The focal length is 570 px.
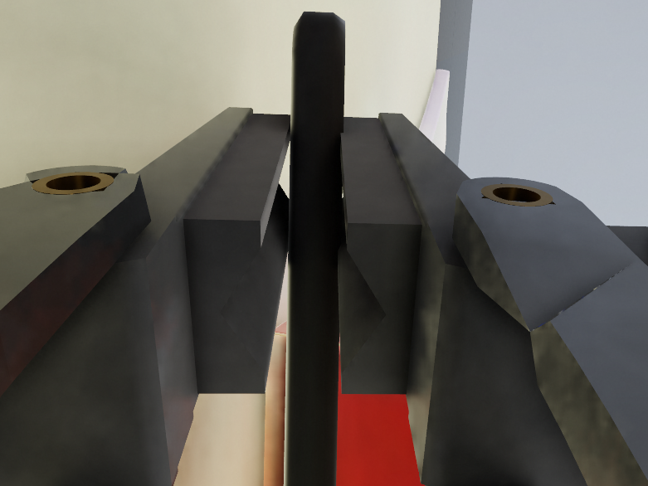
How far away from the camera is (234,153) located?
8.0 centimetres

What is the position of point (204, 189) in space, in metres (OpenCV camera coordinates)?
(-0.013, -0.006, 0.066)

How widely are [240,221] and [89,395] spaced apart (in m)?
0.020

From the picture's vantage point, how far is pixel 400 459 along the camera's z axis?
8.43 inches

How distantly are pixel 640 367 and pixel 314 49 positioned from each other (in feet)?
0.261

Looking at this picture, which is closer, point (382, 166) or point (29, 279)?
point (29, 279)

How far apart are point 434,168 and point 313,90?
0.030m

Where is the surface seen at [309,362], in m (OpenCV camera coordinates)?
(-0.002, 0.020, 0.095)

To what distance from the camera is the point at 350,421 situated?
218 mm

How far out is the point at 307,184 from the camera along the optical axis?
0.309 ft

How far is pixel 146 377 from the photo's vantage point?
4.9 cm

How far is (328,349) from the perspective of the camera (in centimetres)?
9.5

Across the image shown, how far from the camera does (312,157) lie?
0.309 ft

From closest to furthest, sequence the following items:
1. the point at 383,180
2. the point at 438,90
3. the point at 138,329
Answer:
the point at 138,329 → the point at 383,180 → the point at 438,90

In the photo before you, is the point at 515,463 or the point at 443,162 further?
the point at 443,162

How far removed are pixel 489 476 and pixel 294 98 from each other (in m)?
0.065

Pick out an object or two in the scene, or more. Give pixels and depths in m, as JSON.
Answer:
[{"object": "pale curved strip", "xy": [437, 121], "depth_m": 0.482}]

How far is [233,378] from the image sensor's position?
0.212ft
